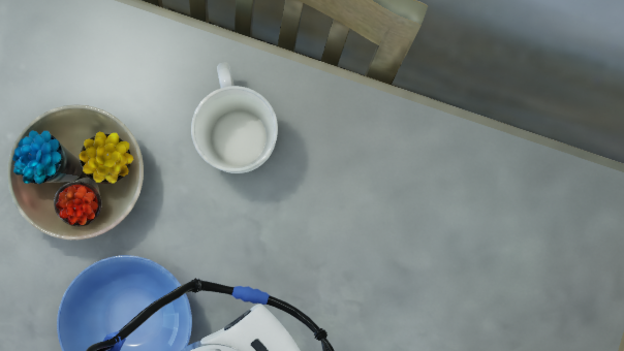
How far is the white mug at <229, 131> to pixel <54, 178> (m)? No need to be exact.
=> 0.2 m
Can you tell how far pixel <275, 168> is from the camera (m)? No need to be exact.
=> 1.3 m
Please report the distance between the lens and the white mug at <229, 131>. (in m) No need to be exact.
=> 1.3 m
